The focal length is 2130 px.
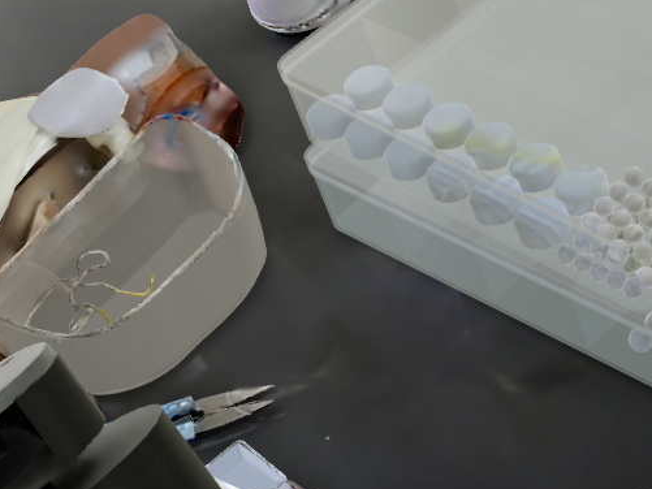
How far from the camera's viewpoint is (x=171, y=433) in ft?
1.532

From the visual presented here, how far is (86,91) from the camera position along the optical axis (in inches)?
39.29

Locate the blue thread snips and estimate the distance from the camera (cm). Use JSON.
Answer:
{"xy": [217, 403], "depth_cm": 90.8}

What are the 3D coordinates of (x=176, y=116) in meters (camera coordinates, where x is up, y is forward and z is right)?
(0.060, 0.992, -0.070)

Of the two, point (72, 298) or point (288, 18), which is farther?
point (288, 18)

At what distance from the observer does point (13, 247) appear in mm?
970

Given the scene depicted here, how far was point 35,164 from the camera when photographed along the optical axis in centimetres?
101.5

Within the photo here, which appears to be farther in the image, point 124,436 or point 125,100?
point 125,100

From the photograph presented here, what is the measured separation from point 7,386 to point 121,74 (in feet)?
2.036

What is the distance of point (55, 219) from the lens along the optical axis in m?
0.962

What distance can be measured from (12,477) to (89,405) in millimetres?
92

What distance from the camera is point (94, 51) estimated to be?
106.9cm

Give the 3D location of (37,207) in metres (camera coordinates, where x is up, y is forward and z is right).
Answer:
(0.017, 0.975, -0.132)

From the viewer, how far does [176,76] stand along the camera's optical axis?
3.449 feet

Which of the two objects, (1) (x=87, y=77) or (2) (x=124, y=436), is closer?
(2) (x=124, y=436)

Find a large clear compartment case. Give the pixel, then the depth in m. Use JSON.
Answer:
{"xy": [463, 256], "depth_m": 0.894}

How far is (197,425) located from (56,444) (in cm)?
46.1

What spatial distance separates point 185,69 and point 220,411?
0.725 ft

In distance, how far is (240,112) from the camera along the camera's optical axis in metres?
1.059
